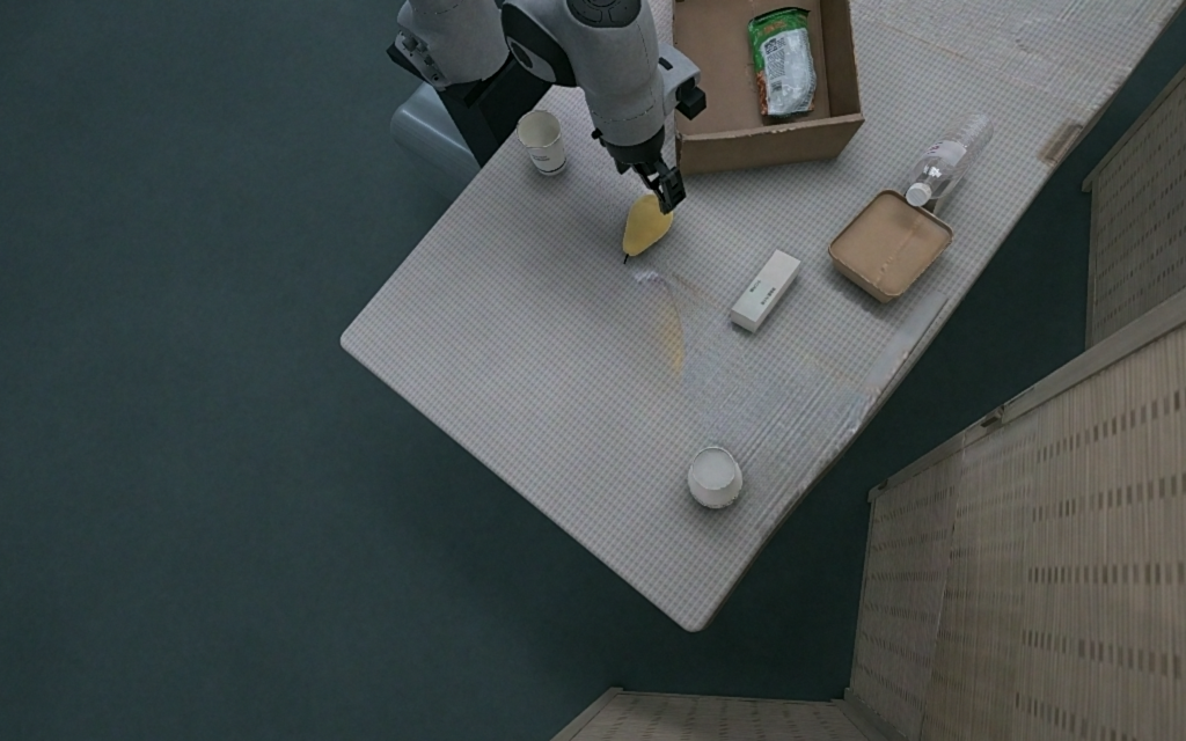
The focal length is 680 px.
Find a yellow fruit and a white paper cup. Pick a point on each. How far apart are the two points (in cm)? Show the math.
Yellow fruit: pixel (638, 232), depth: about 100.0 cm
White paper cup: pixel (546, 131), depth: about 108.9 cm
Offset in the image plane: about 23.0 cm
Depth offset = 108.9 - 100.0 = 8.9 cm
Straight-line distance = sqrt(offset in the image plane^2 + depth offset^2) = sqrt(23.0^2 + 8.9^2) = 24.7 cm
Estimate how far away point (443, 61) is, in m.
1.134
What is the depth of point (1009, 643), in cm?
67.9
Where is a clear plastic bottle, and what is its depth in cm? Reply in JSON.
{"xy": [932, 163], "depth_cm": 87.7}
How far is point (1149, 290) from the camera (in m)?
1.289
